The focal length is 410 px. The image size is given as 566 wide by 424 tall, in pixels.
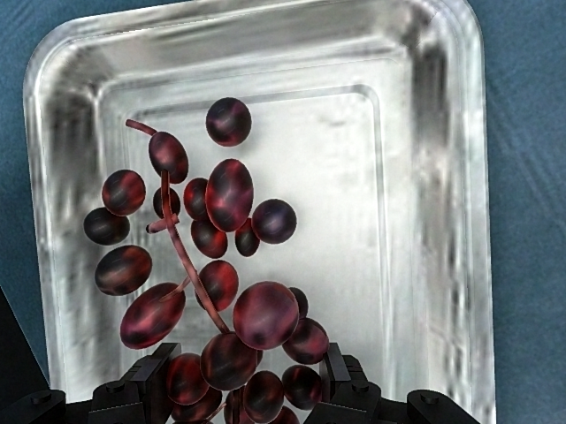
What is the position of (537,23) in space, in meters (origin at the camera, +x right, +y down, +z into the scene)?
(0.099, -0.074, 0.159)

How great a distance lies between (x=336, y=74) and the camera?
0.174 metres

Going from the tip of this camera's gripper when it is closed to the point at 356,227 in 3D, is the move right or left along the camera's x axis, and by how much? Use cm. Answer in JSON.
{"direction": "right", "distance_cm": 4.5}

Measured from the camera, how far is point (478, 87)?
0.146 meters

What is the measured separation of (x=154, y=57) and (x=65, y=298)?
117mm

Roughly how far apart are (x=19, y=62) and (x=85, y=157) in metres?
0.063

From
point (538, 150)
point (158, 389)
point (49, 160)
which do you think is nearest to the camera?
point (158, 389)

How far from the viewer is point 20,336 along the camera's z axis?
271mm

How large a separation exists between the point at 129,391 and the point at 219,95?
125 mm

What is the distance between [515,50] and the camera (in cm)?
16.1

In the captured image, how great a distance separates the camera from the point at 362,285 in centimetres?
17.6

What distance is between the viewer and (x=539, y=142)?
161mm

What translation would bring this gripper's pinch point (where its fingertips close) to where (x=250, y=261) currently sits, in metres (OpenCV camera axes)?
(-0.002, -0.040, 0.025)

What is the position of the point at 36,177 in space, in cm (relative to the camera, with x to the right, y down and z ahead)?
(-11.0, -1.6, 18.2)

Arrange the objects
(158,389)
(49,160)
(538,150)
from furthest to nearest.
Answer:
(49,160) → (538,150) → (158,389)

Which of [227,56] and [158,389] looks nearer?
[158,389]

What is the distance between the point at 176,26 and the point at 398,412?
16.2 cm

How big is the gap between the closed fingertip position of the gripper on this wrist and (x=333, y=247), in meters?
0.061

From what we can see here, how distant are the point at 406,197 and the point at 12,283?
20.2cm

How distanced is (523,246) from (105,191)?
16.1 centimetres

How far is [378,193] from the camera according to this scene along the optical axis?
17.2 cm

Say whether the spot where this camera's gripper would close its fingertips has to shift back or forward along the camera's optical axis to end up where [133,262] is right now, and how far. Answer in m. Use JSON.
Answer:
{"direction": "back", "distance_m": 0.027}

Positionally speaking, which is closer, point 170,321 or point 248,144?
point 170,321

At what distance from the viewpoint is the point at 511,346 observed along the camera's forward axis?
169 millimetres

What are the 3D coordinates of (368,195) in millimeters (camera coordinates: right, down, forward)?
(36, -7, 173)

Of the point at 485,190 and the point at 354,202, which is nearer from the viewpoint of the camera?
the point at 485,190

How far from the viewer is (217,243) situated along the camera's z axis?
0.147m
